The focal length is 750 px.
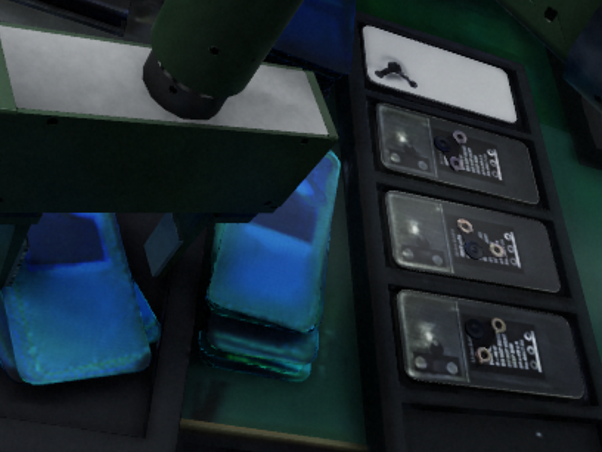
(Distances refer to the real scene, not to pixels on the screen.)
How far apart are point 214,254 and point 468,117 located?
12.71 inches

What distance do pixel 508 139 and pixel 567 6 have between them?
0.49m

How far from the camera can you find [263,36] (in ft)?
0.96

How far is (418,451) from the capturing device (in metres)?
0.49

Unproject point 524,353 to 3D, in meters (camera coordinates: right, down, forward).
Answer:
(0.173, 0.099, 0.563)

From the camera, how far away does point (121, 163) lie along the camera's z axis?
1.115 feet

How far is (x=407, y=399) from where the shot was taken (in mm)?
500

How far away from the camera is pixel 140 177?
355mm

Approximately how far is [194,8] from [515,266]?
0.41 m

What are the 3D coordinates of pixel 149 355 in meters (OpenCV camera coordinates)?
(-0.088, 0.076, 0.446)

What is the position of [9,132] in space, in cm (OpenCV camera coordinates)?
(-10.9, -3.4, 30.1)

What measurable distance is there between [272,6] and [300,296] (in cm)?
25.1

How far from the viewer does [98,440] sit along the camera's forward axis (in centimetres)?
41.6

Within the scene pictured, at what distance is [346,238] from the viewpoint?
1.958 feet

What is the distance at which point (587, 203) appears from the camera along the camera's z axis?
737 mm

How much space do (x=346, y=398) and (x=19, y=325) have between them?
0.22 meters

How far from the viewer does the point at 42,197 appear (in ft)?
1.13
